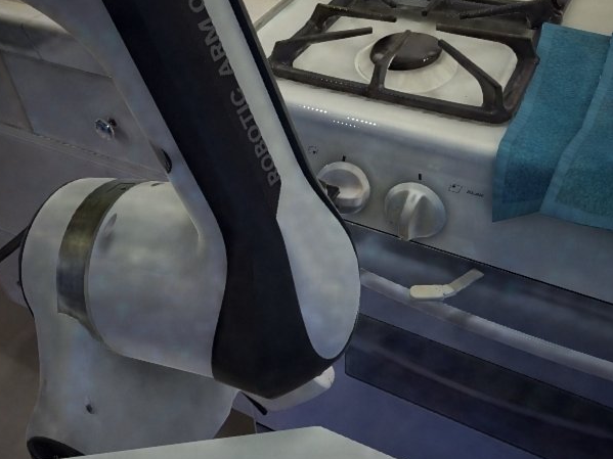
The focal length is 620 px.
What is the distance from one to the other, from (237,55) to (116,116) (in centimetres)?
63.6

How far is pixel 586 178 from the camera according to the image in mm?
488

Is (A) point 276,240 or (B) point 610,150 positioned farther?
(B) point 610,150

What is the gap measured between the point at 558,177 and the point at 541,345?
0.518 ft

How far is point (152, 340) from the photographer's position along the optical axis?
0.281 meters

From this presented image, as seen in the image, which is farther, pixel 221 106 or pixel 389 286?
pixel 389 286

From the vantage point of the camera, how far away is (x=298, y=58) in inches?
27.04

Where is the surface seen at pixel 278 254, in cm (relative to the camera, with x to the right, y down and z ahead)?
(-1.1, 1.0, 24.6)

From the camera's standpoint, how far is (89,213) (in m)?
0.298

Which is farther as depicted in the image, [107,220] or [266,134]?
[107,220]

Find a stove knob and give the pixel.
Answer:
(426,219)

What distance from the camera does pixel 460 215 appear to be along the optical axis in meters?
0.573

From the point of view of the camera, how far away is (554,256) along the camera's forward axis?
0.548 metres

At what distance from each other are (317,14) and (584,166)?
1.181 feet

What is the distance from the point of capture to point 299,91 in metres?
0.628

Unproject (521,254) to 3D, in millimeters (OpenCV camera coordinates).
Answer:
(192, 22, 561)

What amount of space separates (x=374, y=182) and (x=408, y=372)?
0.911ft

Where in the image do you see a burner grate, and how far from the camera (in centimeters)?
(499,108), 56.3 centimeters

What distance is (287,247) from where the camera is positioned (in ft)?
0.825
